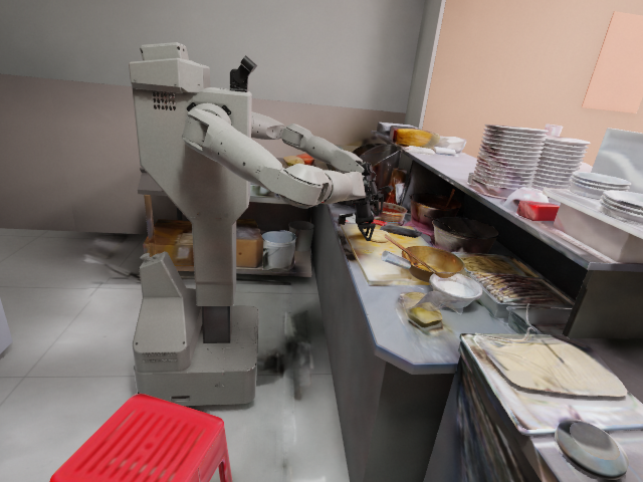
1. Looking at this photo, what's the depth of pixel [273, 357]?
2.04 m
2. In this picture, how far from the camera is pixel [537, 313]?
1.13 m
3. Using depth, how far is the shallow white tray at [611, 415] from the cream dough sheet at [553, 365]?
0.13 m
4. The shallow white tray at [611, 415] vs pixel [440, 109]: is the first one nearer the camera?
Yes
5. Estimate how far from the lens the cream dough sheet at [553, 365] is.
0.79 m
